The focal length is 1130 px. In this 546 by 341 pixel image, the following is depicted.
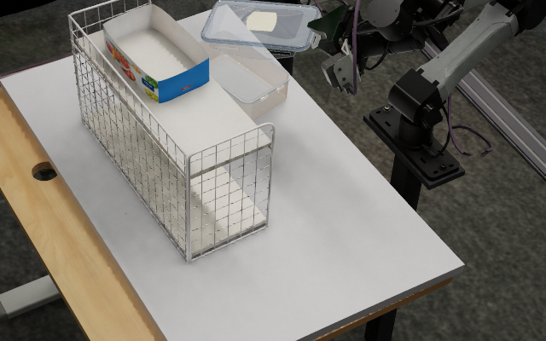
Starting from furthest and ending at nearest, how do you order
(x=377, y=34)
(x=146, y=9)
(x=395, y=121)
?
(x=395, y=121)
(x=146, y=9)
(x=377, y=34)

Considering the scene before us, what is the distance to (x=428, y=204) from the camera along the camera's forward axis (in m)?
2.82

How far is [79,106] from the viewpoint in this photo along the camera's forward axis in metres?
2.06

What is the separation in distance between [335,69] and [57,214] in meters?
0.55

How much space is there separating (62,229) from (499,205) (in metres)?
1.29

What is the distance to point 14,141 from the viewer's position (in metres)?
2.08

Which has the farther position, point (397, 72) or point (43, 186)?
point (397, 72)

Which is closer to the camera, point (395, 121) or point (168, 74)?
point (168, 74)

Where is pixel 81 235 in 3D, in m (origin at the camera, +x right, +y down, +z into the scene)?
(-0.325, 0.111, 1.924)

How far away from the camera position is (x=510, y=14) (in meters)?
1.99

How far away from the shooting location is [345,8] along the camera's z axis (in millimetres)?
1904

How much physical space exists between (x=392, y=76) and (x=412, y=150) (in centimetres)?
112.8

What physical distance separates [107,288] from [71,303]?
0.07 m

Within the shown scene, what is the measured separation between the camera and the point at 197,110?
1.83 meters

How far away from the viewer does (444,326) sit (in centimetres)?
256.2

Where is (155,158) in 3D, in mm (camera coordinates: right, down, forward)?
(-208, -20, 2009)

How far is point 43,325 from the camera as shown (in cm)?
251.5
